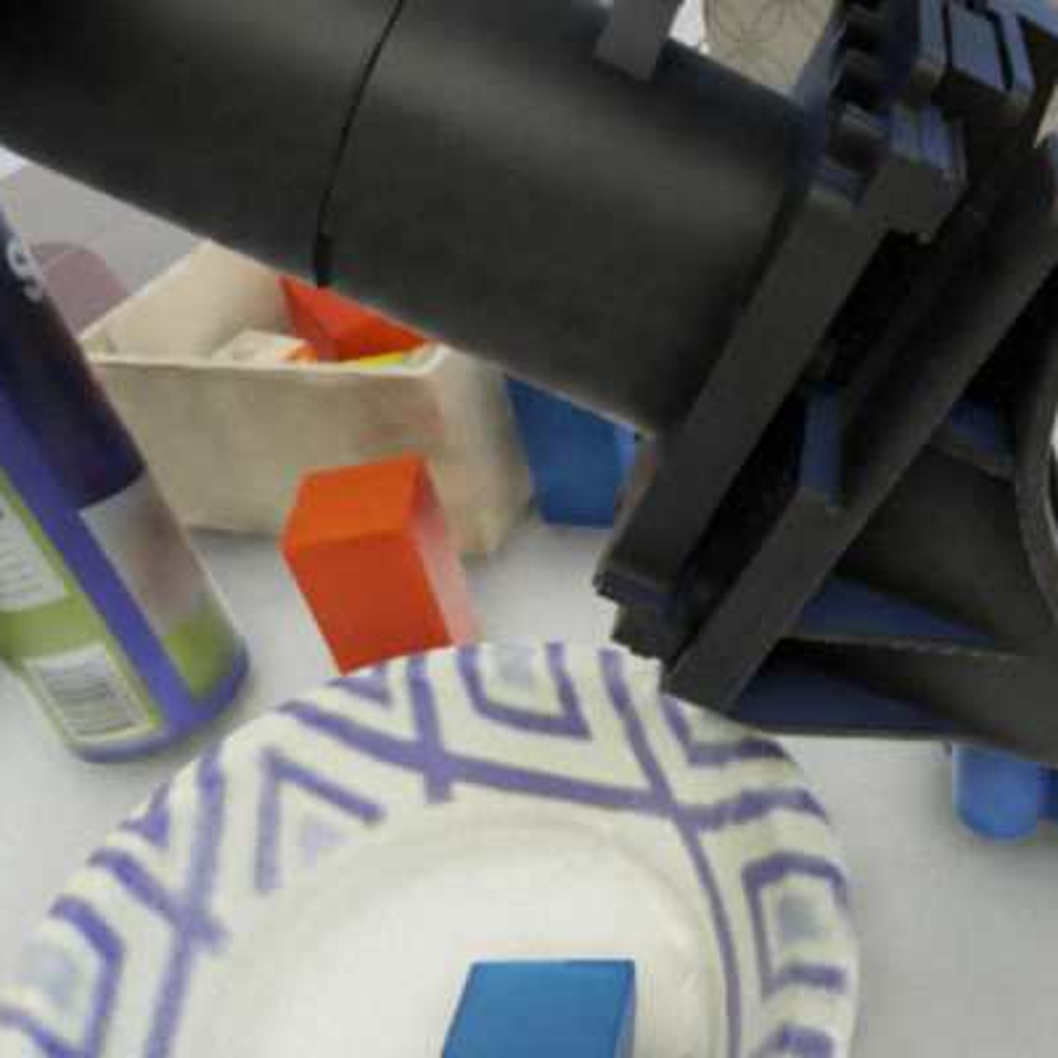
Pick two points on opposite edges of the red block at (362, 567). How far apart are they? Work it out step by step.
Actual span ≈ 3.9 cm
Edges: (299, 589), (451, 538)
Span in the image = sqrt((451 - 299)^2 + (589 - 538)^2) = 160 px
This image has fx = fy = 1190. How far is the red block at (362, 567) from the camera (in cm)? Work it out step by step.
Depth = focal length * actual span / span in the image = 1190 * 3.9 / 160 = 29.0 cm
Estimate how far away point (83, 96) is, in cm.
15.5
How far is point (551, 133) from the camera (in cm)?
15.7
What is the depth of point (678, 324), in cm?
16.5
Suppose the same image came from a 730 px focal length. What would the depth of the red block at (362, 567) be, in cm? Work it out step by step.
Depth = focal length * actual span / span in the image = 730 * 3.9 / 160 = 17.8 cm
